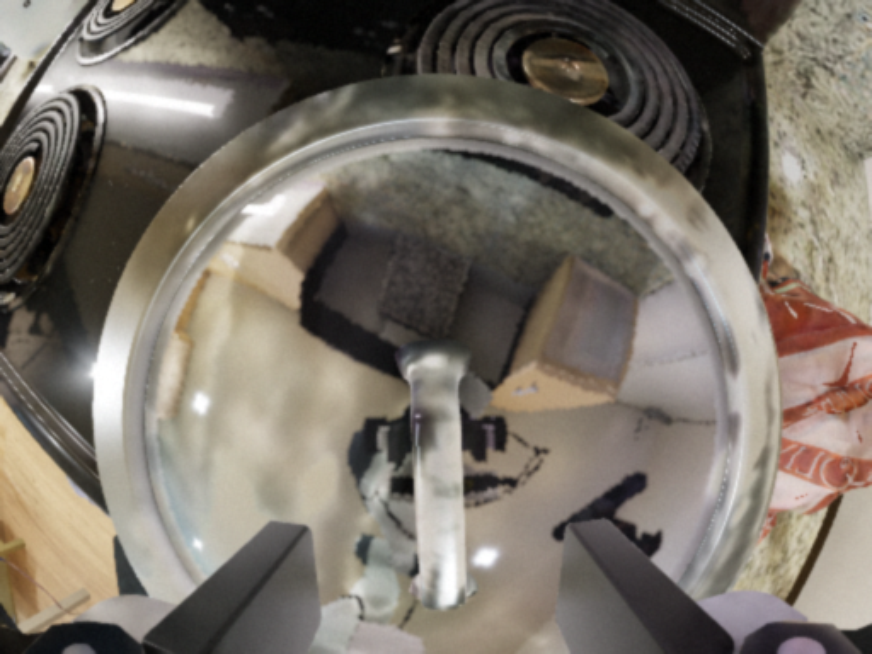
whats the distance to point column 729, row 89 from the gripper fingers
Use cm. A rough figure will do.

37

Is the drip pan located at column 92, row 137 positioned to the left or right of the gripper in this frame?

left

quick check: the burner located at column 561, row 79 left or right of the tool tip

right

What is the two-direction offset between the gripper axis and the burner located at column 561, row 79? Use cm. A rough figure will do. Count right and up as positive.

7, 20

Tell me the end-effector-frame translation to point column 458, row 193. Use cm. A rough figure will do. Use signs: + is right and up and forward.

1, 10, 7

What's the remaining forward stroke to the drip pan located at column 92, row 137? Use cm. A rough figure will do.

16

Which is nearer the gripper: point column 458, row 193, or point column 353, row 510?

point column 353, row 510

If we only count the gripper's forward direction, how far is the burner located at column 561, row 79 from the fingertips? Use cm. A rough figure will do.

12

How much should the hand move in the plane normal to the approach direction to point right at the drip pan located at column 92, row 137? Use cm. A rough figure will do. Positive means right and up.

-32, 24

